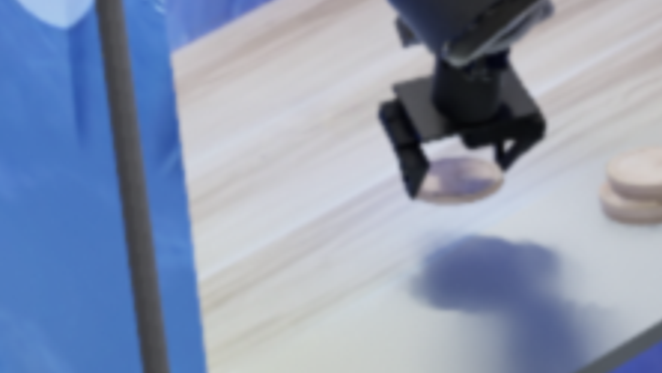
How far off is point (645,150) from the round coaster at pixel (660,174), in meters?
Answer: 0.05
Distance from camera to point (645,150) minus distance to point (132,261): what is it, in meters?
Answer: 0.68
Please identify which of the round coaster at pixel (660,174) and point (96,4) is nearest the camera.
Answer: point (96,4)
What's the camera's distance to point (448,174), in meters?
Answer: 4.27
How far does point (138,198) lie from the point of view of this shot, in meters?
Answer: 3.66
